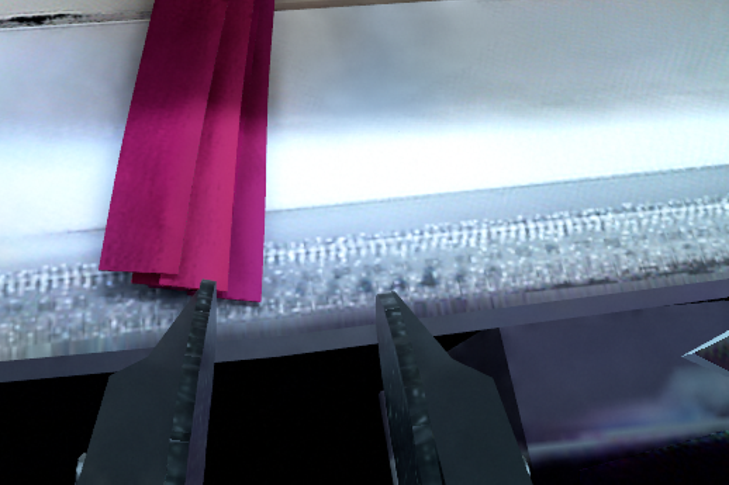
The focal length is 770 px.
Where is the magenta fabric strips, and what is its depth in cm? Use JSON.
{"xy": [159, 156], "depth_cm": 23.8}
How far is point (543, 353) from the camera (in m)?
0.55
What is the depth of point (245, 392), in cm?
95.2
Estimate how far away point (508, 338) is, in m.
0.55
